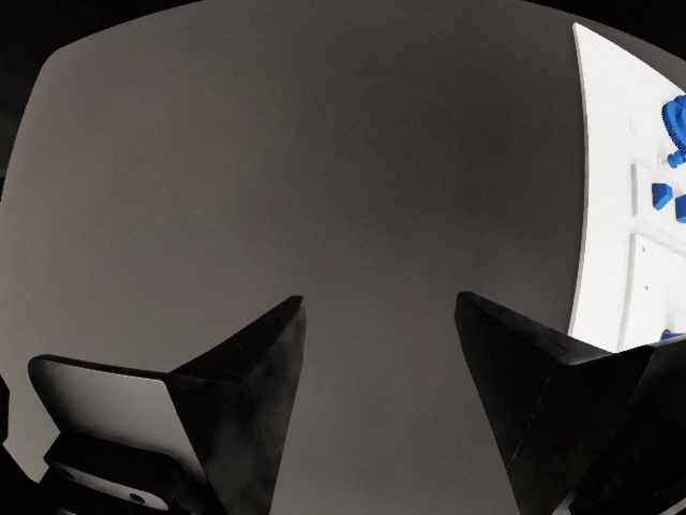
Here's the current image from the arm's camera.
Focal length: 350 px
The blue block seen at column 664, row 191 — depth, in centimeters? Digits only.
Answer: 19.0
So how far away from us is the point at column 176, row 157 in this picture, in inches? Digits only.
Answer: 8.9
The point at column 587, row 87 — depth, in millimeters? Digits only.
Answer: 229
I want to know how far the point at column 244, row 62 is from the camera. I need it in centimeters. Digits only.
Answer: 23.9
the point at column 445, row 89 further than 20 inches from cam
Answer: no
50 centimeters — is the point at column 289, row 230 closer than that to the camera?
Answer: yes
